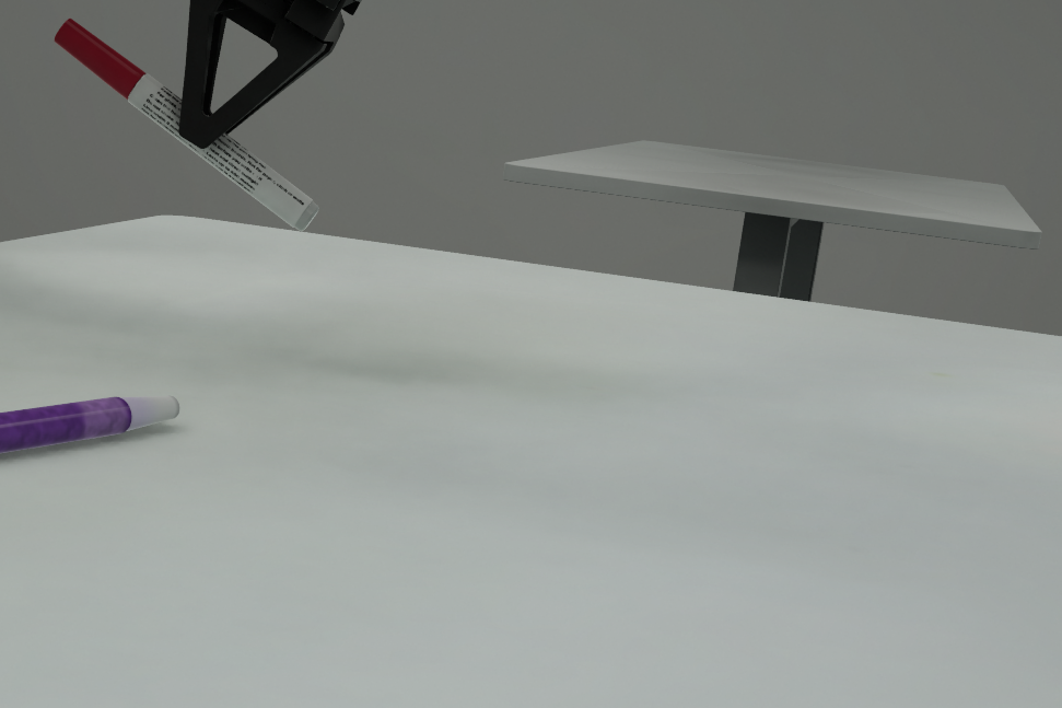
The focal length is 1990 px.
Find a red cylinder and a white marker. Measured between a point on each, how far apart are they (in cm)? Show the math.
Red cylinder: pixel (95, 57), depth ≈ 95.0 cm
White marker: pixel (226, 161), depth ≈ 95.8 cm
Difference across the image ≈ 7.8 cm
Depth difference = 95.8 - 95.0 = 0.8 cm
Straight-line distance = √(difference across the image² + depth difference²) = √(7.8² + 0.8²) = 7.8 cm
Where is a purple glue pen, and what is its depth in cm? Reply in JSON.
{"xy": [82, 426], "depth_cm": 79.5}
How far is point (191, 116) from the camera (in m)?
0.949
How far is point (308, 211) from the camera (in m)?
0.963
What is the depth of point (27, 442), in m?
0.771
